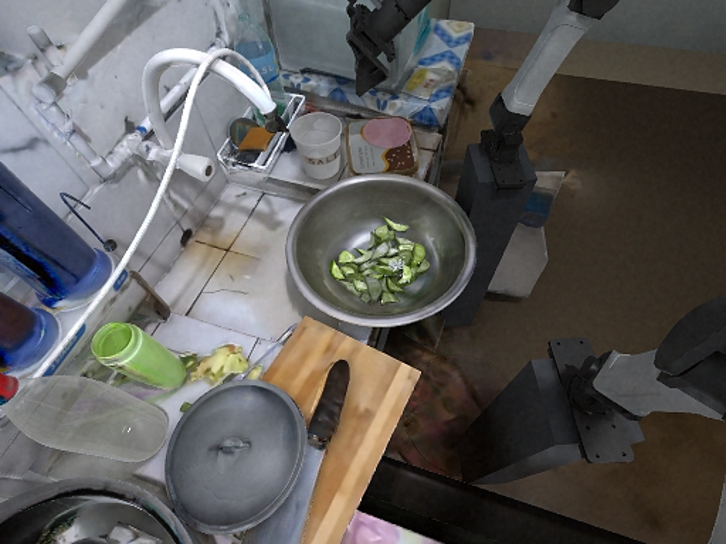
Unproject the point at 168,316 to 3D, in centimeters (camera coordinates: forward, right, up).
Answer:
(74.5, -37.5, -8.6)

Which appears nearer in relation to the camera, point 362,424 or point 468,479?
point 362,424

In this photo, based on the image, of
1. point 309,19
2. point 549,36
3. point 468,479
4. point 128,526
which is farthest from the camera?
point 468,479

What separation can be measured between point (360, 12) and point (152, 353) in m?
0.663

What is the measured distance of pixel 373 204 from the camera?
2.700 feet

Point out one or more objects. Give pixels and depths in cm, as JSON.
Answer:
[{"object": "metal pot lid", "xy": [224, 435], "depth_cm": 58.9}, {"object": "wooden cutting board", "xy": [299, 360], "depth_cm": 68.1}, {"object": "green tumbler", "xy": [124, 357], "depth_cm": 53.8}, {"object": "cleaver", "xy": [328, 414], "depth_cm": 59.9}, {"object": "clear plastic bottle", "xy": [107, 421], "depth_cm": 48.7}, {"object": "steel bowl", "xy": [309, 234], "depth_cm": 76.7}]

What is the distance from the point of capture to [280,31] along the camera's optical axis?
3.136 ft

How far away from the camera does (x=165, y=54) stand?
49.4 cm

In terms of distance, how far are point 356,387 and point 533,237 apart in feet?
4.218

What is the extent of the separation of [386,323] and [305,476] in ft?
0.844

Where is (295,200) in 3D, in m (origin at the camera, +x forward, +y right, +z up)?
(1.001, -0.174, 0.185)

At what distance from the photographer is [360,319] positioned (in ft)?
2.038

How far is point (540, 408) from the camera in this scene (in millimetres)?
655

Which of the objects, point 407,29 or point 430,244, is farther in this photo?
point 407,29

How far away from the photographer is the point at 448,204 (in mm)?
748

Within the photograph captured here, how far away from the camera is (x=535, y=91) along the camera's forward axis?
782 mm

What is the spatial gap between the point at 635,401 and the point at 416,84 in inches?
33.79

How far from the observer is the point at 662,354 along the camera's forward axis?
1.047 ft
